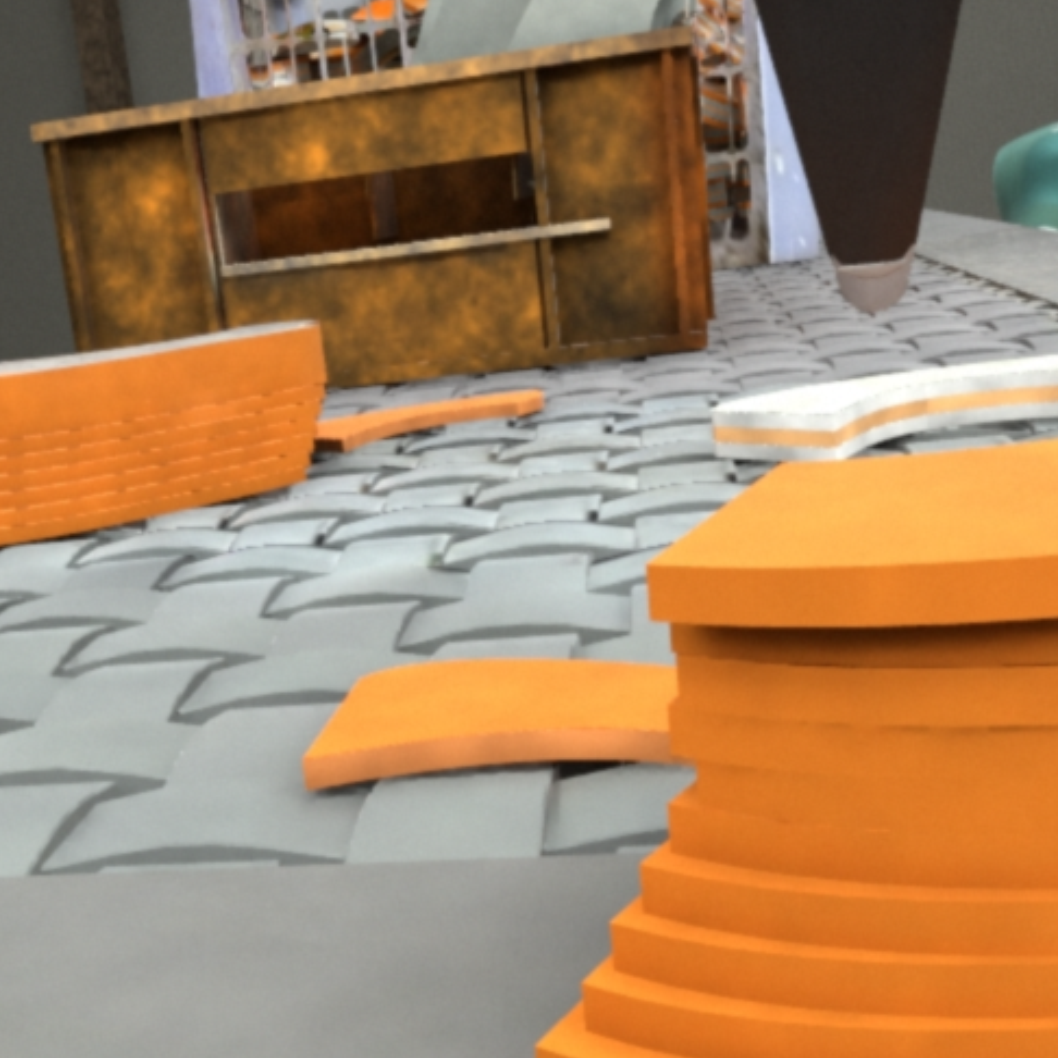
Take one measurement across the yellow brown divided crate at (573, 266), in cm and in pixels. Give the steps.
Physical size ≈ 27.9 cm
Edge pixels: (63, 279), (704, 185)
Size in the image = √((704 - 63)² + (279 - 185)²) = 648 px
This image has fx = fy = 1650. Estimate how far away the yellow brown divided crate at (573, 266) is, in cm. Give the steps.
Distance = focal length · physical size / size in the image = 1650 · 27.9 / 648 = 71.0 cm
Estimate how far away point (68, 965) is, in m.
0.184
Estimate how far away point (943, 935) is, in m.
0.123
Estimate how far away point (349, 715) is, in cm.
24.5
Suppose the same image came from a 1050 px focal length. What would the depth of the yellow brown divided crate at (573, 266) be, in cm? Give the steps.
Distance = focal length · physical size / size in the image = 1050 · 27.9 / 648 = 45.2 cm
